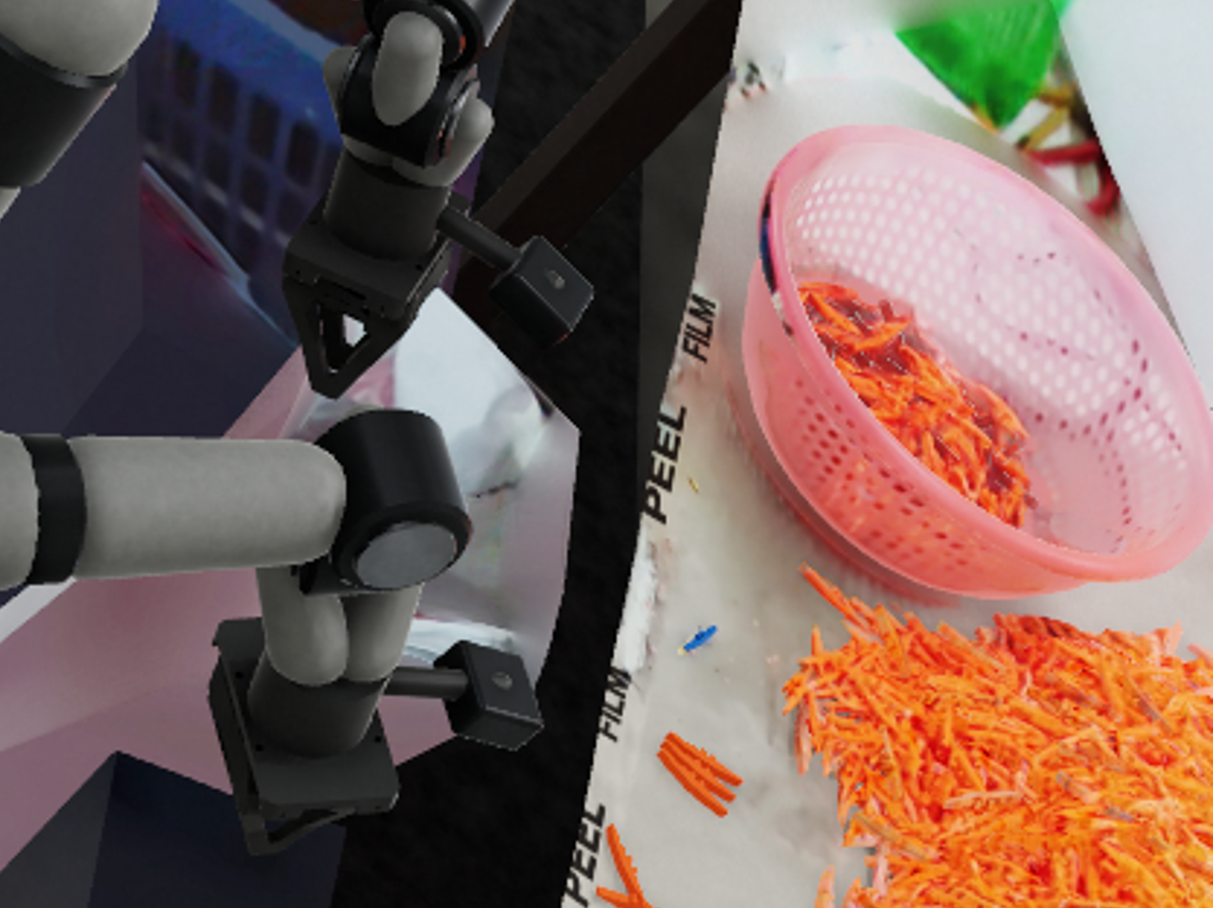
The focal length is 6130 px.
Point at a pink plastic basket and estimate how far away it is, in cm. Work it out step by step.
Location: (975, 216)
Edge pixels: (765, 182), (1158, 575)
Apparent size = sqrt((1158 - 765)**2 + (575 - 182)**2) = 556 px
Physical size ~ 30.7 cm
Depth = focal length * physical size / apparent size = 6130 * 30.7 / 556 = 338.5 cm
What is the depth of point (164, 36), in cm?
399.0
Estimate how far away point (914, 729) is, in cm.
332.9
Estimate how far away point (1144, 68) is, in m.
3.791
